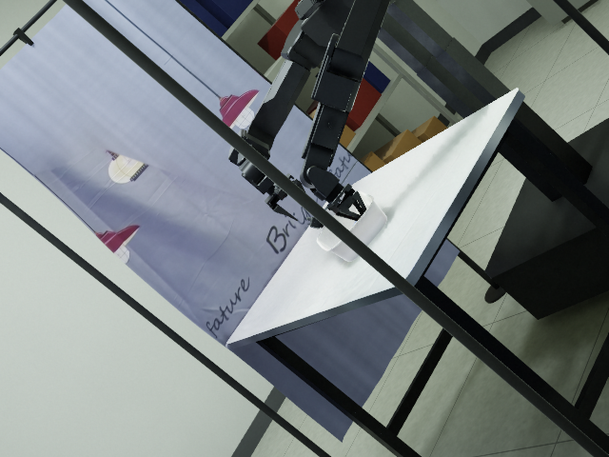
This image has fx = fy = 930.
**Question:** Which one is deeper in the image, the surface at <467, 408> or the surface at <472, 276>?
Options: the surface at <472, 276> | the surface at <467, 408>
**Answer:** the surface at <472, 276>

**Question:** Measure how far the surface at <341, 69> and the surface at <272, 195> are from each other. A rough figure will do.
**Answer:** 0.4 m

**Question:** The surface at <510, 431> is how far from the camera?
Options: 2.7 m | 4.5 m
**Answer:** 2.7 m

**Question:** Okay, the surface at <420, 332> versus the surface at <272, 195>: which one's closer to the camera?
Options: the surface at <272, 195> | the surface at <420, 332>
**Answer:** the surface at <272, 195>

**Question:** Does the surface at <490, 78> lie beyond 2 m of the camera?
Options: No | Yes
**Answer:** Yes

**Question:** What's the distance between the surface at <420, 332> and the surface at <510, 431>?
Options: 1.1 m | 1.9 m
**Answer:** 1.1 m

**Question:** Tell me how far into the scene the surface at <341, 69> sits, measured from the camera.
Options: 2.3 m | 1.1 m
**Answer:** 2.3 m

